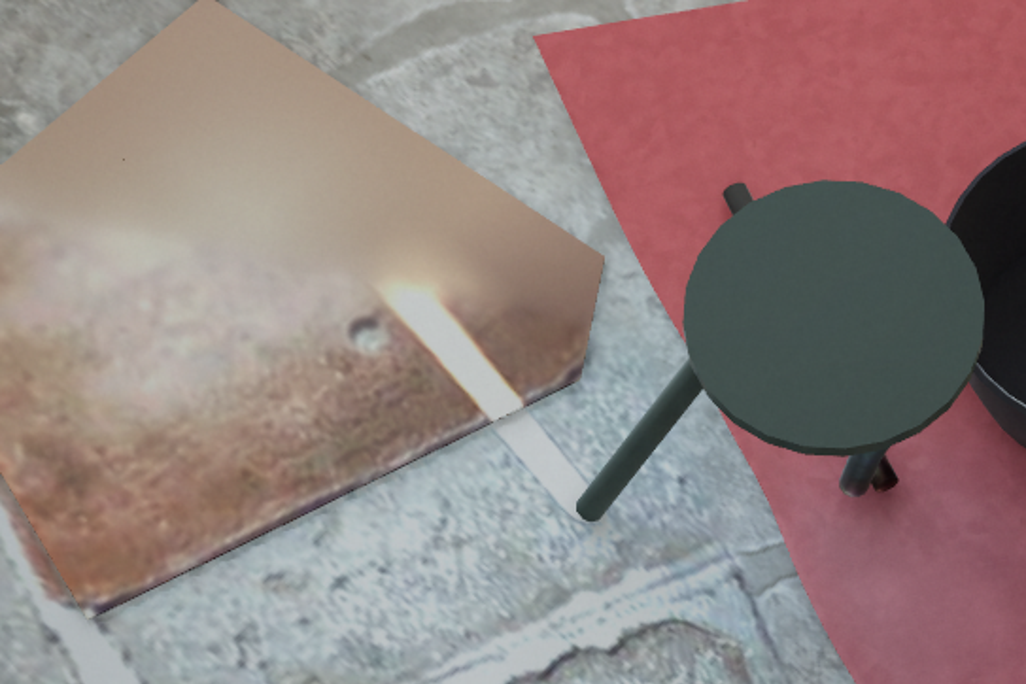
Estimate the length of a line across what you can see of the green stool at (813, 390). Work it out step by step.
Physical span: about 21.8 cm
Opposite edges: (684, 329), (911, 436)
Span in the image = sqrt((911 - 684)^2 + (436 - 329)^2) = 251 px
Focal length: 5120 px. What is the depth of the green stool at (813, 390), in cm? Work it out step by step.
Distance from the camera = focal length * physical span / span in the image = 5120 * 21.8 / 251 = 444.7 cm
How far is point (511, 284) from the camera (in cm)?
479.3
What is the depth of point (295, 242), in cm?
481.8
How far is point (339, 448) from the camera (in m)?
4.720
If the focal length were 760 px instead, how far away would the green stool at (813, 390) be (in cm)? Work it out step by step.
Distance from the camera = focal length * physical span / span in the image = 760 * 21.8 / 251 = 66.0 cm
